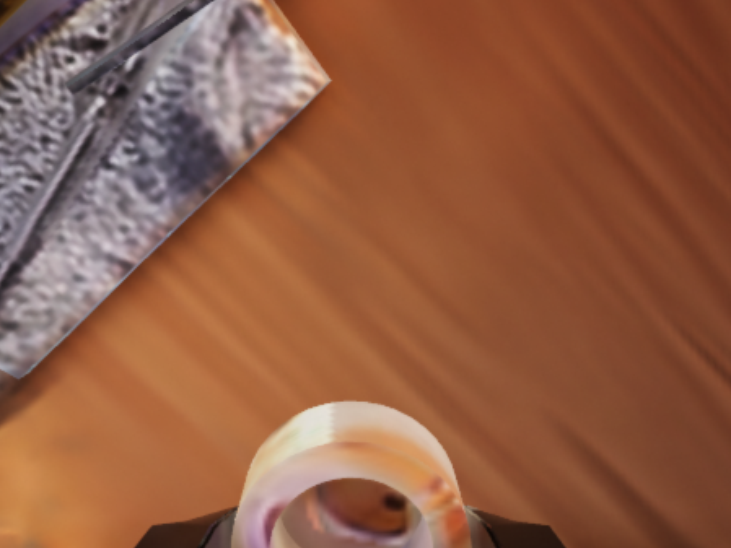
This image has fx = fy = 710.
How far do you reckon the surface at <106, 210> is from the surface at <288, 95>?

About 2.4in

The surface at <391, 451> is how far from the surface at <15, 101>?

About 5.7in

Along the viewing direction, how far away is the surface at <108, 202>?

About 8.0in

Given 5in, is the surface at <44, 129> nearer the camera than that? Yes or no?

No

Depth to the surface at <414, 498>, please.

About 5.8in

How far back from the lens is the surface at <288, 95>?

About 7.8in

